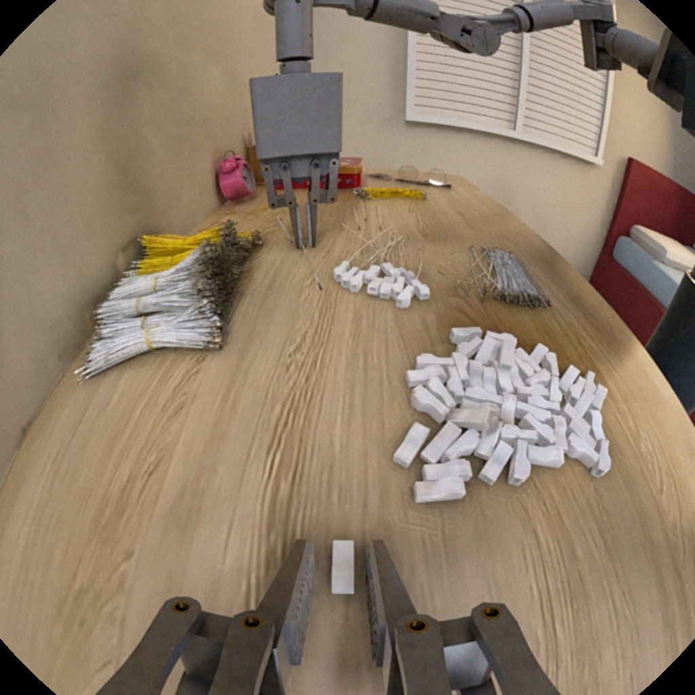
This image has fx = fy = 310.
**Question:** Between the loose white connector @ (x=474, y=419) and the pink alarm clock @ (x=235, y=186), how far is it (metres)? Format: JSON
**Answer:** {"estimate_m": 0.586}

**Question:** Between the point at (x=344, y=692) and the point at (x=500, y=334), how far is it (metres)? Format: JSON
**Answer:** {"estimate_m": 0.261}

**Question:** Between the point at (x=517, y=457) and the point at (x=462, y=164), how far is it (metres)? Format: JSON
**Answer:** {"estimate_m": 1.717}

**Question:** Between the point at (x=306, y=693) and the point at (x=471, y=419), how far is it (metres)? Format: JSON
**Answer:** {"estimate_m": 0.171}

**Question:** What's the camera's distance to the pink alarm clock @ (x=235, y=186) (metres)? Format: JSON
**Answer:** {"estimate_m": 0.528}

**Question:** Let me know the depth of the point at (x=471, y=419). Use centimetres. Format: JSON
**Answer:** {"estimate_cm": 17.1}

